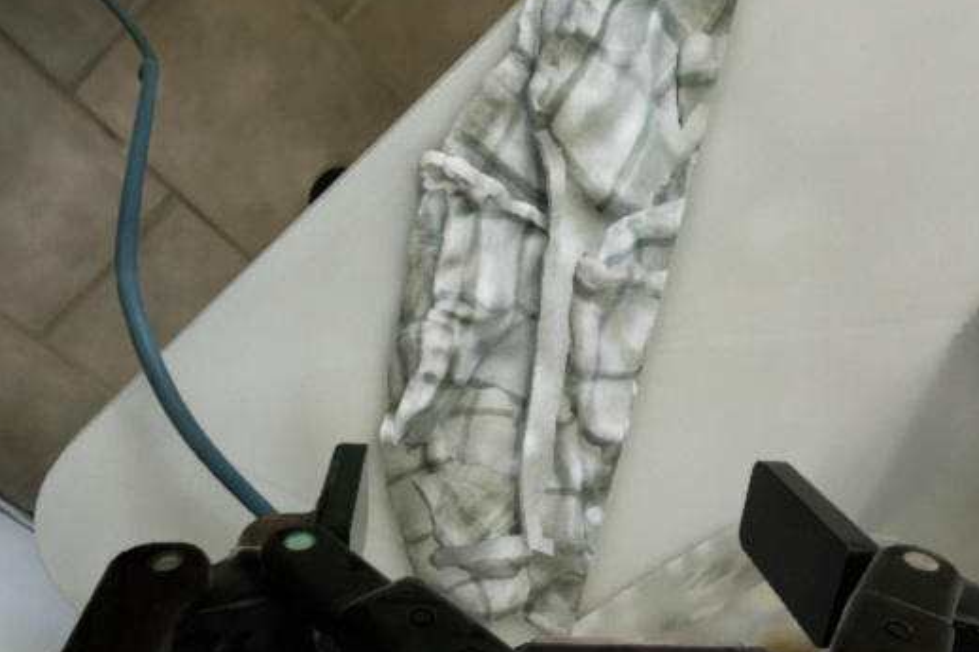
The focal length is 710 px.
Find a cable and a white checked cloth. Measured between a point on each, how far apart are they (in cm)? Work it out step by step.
Cable: at (131, 189), depth ~ 33.1 cm
White checked cloth: at (632, 76), depth ~ 26.0 cm
Difference across the image ~ 21.5 cm
Depth difference = 33.1 - 26.0 = 7.1 cm
Distance = sqrt(difference across the image**2 + depth difference**2) = sqrt(21.5**2 + 7.1**2) = 22.6 cm
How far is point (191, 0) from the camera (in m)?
0.872
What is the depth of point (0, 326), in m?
1.031
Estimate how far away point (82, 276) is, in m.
1.012
